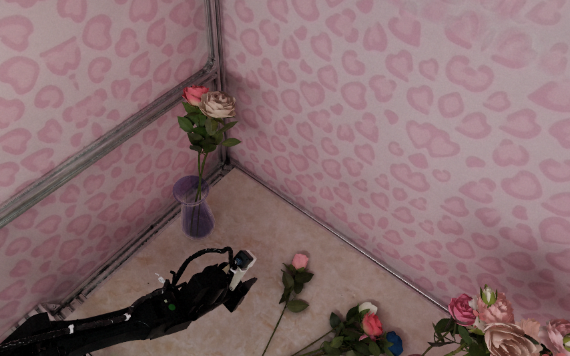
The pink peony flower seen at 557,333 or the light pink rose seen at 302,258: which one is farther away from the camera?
light pink rose
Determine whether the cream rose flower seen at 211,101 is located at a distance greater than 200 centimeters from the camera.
no
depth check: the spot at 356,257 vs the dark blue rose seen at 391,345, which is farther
spot at 356,257
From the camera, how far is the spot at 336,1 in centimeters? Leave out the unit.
80.5
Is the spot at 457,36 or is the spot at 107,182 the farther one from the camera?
spot at 107,182
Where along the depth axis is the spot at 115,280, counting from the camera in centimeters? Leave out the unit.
112.9
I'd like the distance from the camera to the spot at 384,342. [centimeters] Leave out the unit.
104.7
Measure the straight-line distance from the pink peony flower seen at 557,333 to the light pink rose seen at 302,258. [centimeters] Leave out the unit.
69.0
